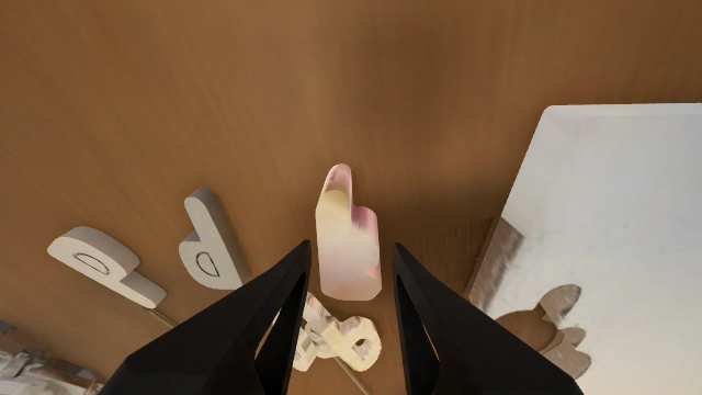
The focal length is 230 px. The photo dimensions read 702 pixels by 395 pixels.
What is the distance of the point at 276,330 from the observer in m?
0.093

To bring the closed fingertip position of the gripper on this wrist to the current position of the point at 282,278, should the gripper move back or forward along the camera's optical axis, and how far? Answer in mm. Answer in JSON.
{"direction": "back", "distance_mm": 42}

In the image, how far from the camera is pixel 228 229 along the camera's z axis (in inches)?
4.85

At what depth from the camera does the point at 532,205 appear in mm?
92

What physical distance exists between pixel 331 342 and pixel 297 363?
0.132 feet

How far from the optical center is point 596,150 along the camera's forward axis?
76 millimetres

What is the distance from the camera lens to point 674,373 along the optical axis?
0.461 ft

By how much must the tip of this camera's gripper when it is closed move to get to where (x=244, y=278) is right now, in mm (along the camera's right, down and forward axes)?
(-63, 20, 18)

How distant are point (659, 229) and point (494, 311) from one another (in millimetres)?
71

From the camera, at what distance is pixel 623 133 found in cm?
7.3

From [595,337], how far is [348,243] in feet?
0.487

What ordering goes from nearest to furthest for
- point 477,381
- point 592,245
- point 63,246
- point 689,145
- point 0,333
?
1. point 477,381
2. point 689,145
3. point 592,245
4. point 63,246
5. point 0,333

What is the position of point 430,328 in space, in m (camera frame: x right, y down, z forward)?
(0.022, 0.036, 0.064)

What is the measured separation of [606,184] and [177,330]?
136 millimetres

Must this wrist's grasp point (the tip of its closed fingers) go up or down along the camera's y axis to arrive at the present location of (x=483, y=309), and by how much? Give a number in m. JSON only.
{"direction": "down", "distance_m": 0.034}

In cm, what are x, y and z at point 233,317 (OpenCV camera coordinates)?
(-2.9, 2.9, 5.7)

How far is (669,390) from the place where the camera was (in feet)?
0.494

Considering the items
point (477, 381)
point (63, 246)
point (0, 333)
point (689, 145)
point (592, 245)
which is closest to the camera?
point (477, 381)

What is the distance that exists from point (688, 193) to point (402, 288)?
106 millimetres

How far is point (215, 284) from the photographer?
0.445 ft

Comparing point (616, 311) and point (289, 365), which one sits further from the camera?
point (616, 311)

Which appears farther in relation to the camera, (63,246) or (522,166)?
(63,246)

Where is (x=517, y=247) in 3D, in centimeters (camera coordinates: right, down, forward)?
(7.1, 2.1, 10.0)

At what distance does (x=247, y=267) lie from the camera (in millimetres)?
140

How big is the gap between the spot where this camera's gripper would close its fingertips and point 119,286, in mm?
145

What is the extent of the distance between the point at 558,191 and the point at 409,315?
73 mm

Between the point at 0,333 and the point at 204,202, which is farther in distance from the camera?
the point at 0,333
